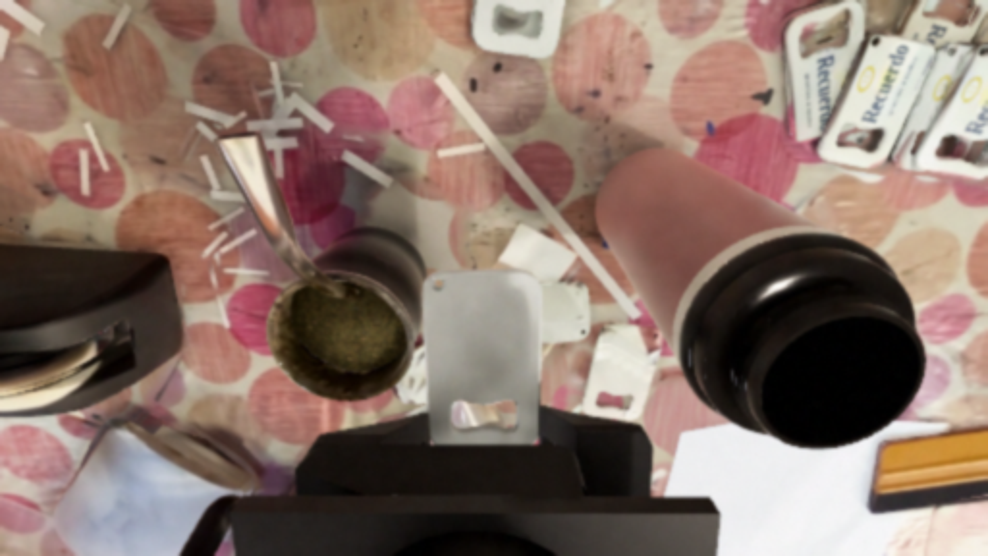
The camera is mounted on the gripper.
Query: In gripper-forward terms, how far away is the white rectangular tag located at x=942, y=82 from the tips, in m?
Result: about 0.127 m
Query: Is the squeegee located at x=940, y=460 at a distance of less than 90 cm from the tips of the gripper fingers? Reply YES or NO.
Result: YES
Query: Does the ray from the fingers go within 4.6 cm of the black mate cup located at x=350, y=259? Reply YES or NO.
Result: NO
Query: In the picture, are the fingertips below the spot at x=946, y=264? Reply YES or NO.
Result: YES
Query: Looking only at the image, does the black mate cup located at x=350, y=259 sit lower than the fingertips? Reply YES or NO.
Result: NO
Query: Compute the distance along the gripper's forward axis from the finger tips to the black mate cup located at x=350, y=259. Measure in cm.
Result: about 8.0 cm
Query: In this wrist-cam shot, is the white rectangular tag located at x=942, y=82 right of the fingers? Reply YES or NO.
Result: YES
